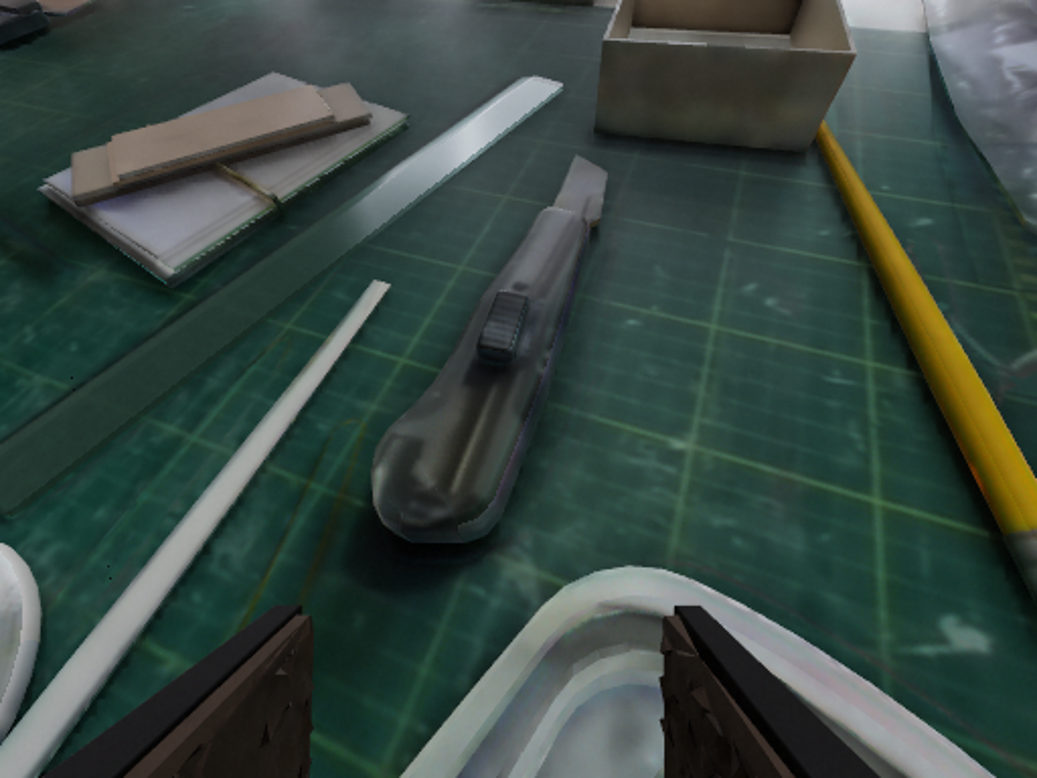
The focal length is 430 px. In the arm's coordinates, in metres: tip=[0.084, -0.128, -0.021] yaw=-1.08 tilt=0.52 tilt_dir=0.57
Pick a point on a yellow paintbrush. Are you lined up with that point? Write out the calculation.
Yellow paintbrush: at (989, 458)
Going straight down, the gripper lands at: (503, 687)
Offset right in the picture: about 0.129 m
Offset up in the picture: about 0.050 m
Picture right, in the arm's axes = (cos(yaw), sin(yaw)) = (cos(-1.08), sin(-1.08)) = (0.471, -0.882)
Picture up, in the arm's axes = (-sin(yaw), cos(yaw)) = (0.882, 0.471)
Move = offset right * picture right + offset up * picture up = 0.129 * (0.471, -0.882) + 0.050 * (0.882, 0.471) = (0.105, -0.090) m
Target = tip + move = (0.084, -0.128) + (0.105, -0.090) = (0.189, -0.218) m
Length of the move = sqrt(0.105^2 + (-0.090)^2) = 0.138 m
Lined up (within 0.02 m)? 0.138 >= 0.02, so no
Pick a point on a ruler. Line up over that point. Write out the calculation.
Ruler: at (77, 420)
Going straight down, the gripper lands at: (503, 687)
Offset right in the picture: about -0.142 m
Offset up in the picture: about 0.071 m
Picture right, in the arm's axes = (cos(yaw), sin(yaw)) = (cos(-1.08), sin(-1.08)) = (0.471, -0.882)
Picture up, in the arm's axes = (-sin(yaw), cos(yaw)) = (0.882, 0.471)
Move = offset right * picture right + offset up * picture up = -0.142 * (0.471, -0.882) + 0.071 * (0.882, 0.471) = (-0.004, 0.159) m
Target = tip + move = (0.084, -0.128) + (-0.004, 0.159) = (0.080, 0.031) m
Length of the move = sqrt((-0.004)^2 + 0.159^2) = 0.159 m
Lined up before moving (within 0.02 m)? 0.159 >= 0.02, so no
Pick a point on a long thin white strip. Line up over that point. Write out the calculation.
Long thin white strip: at (96, 651)
Going straight down, the gripper lands at: (503, 687)
Offset right in the picture: about -0.101 m
Offset up in the picture: about 0.006 m
Picture right, in the arm's axes = (cos(yaw), sin(yaw)) = (cos(-1.08), sin(-1.08)) = (0.471, -0.882)
Picture up, in the arm's axes = (-sin(yaw), cos(yaw)) = (0.882, 0.471)
Move = offset right * picture right + offset up * picture up = -0.101 * (0.471, -0.882) + 0.006 * (0.882, 0.471) = (-0.042, 0.092) m
Target = tip + move = (0.084, -0.128) + (-0.042, 0.092) = (0.042, -0.036) m
Length of the move = sqrt((-0.042)^2 + 0.092^2) = 0.101 m
Lined up before moving (within 0.02 m)? 0.101 >= 0.02, so no
